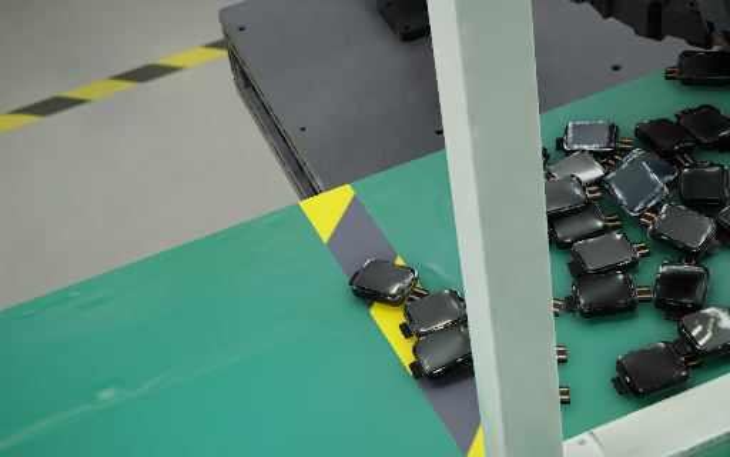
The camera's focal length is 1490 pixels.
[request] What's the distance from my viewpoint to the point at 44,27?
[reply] 2.756 meters
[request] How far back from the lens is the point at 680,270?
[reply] 1.006 meters
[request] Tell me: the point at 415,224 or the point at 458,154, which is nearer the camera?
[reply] The point at 458,154
